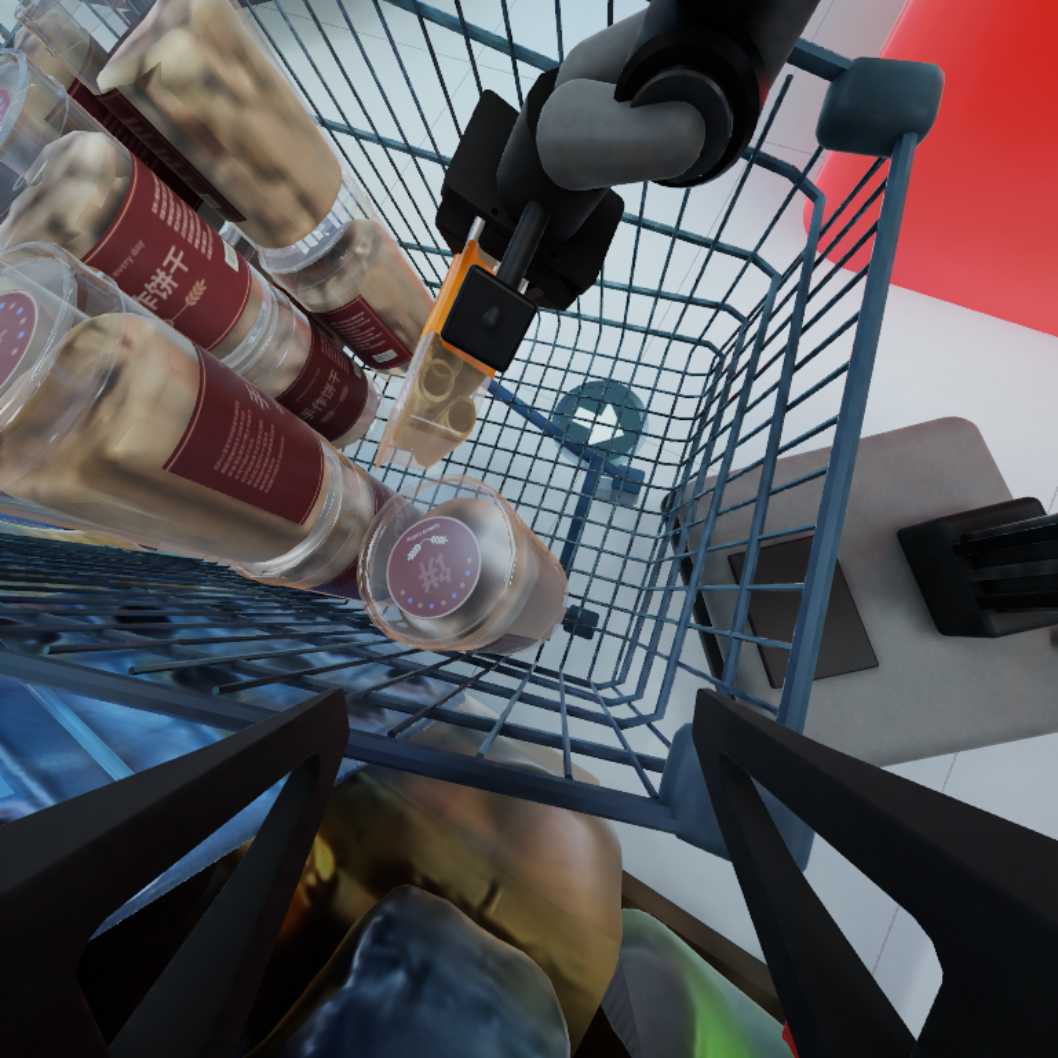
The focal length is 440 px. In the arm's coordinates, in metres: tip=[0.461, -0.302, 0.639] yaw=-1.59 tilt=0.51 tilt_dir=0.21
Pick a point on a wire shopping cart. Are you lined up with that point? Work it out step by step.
Wire shopping cart: at (894, 109)
Spot straight below the gripper: (574, 632)
Offset right in the image ≈ 0.162 m
Offset up in the image ≈ 0.251 m
Image right, in the arm's axes = (cos(yaw), sin(yaw)) = (cos(-1.59), sin(-1.59)) = (-0.019, -1.000)
Image up, in the arm's axes = (-sin(yaw), cos(yaw)) = (1.000, -0.019)
Move = offset right * image right + offset up * image up = 0.162 * (-0.019, -1.000) + 0.251 * (1.000, -0.019) = (0.248, -0.167) m
Target = tip + move = (0.461, -0.302) + (0.248, -0.167) = (0.709, -0.469) m
Length of the move = sqrt(0.248^2 + (-0.167)^2) = 0.299 m
Lined up (within 0.02 m)? 0.299 >= 0.02, so no
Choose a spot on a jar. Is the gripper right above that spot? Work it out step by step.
Jar: at (164, 482)
Spot straight below the gripper: (574, 632)
Offset right in the image ≈ -0.175 m
Offset up in the image ≈ 0.083 m
Image right, in the arm's axes = (cos(yaw), sin(yaw)) = (cos(-1.59), sin(-1.59)) = (-0.019, -1.000)
Image up, in the arm's axes = (-sin(yaw), cos(yaw)) = (1.000, -0.019)
Move = offset right * image right + offset up * image up = -0.175 * (-0.019, -1.000) + 0.083 * (1.000, -0.019) = (0.086, 0.173) m
Target = tip + move = (0.461, -0.302) + (0.086, 0.173) = (0.547, -0.129) m
Length of the move = sqrt(0.086^2 + 0.173^2) = 0.193 m
Lined up (within 0.02 m)? 0.193 >= 0.02, so no
